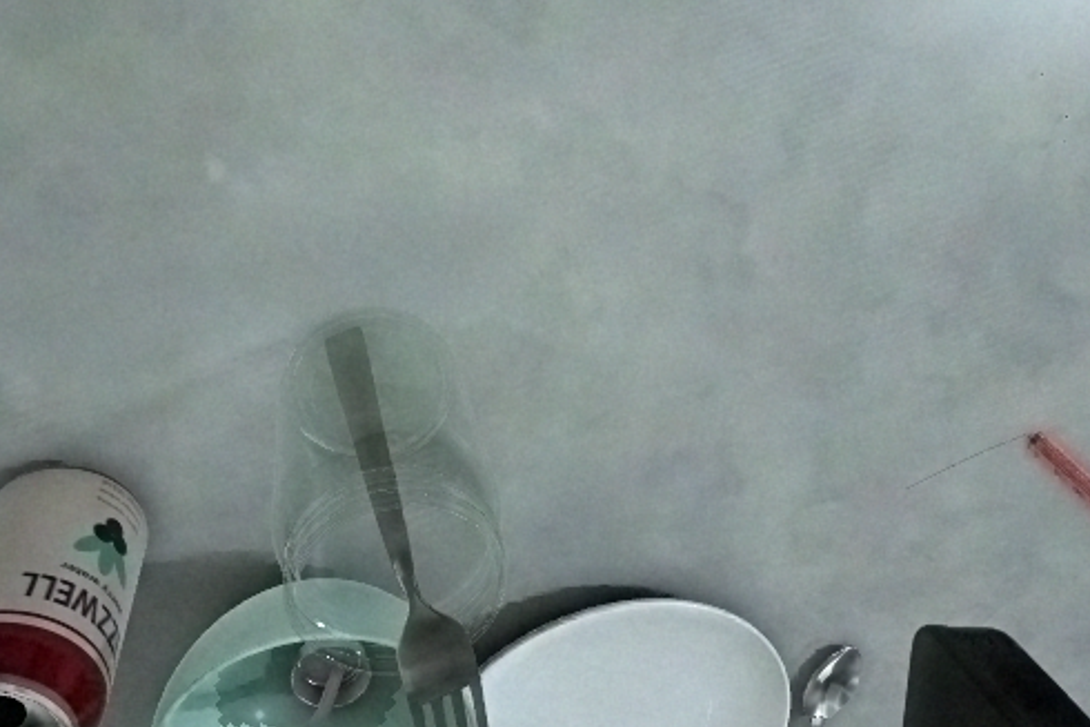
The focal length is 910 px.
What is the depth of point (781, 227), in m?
0.398
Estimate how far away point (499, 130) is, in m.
0.357
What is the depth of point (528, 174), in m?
0.367
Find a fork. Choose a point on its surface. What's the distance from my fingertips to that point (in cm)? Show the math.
Where the fingertips would meet: at (447, 630), depth ≈ 9.8 cm
Fork: at (437, 659), depth ≈ 28.2 cm
Ahead = object depth − fingertip depth = 28.2 − 9.8 = 18.4 cm
Right of the fingertips ≈ -1.1 cm
Down from the fingertips ≈ 6.9 cm
Distance = √(ahead² + right² + down²) = √(18.4² + (-1.1)² + 6.9²) = 19.7 cm
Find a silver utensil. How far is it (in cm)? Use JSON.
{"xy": [314, 688], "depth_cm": 44.7}
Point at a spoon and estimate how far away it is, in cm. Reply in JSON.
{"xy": [833, 685], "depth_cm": 52.5}
